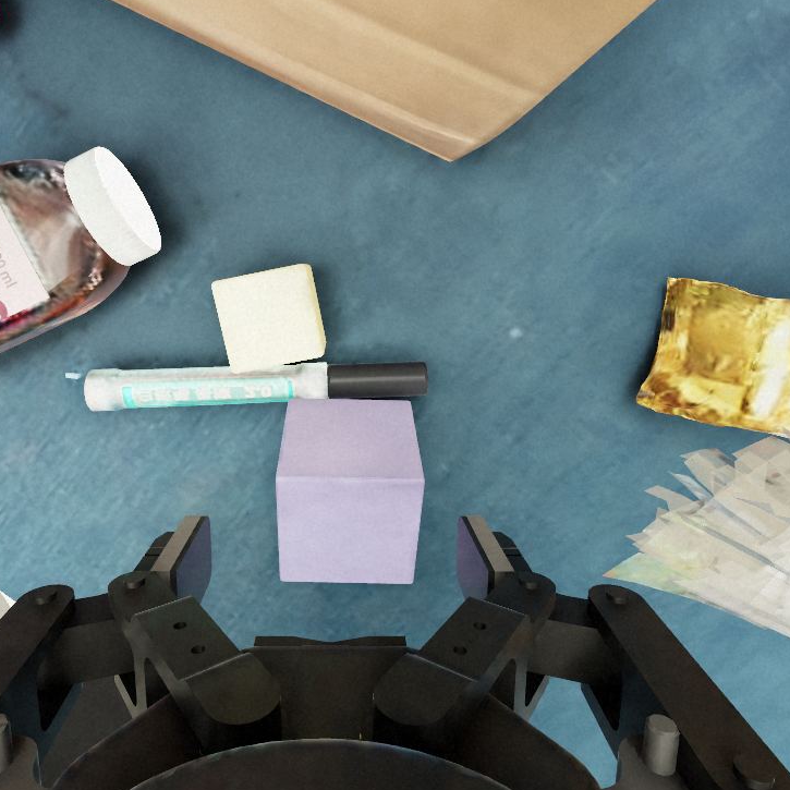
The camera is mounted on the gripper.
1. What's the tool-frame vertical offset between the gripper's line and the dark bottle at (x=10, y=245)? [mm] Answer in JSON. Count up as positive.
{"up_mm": 93}
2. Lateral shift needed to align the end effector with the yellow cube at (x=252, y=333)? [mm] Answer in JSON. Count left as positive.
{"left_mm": 30}
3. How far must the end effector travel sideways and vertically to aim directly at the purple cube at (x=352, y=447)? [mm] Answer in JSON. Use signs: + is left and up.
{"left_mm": -6, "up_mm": 23}
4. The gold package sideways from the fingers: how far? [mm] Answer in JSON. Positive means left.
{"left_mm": -158}
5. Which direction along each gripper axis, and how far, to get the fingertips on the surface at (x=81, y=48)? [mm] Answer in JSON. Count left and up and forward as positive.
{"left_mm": 100, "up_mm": 170, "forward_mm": 74}
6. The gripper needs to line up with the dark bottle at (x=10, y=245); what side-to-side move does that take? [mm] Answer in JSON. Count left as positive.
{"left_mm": 113}
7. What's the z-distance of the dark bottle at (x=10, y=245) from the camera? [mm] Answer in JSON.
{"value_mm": 204}
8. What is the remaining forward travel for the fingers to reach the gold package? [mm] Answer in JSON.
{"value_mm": 27}
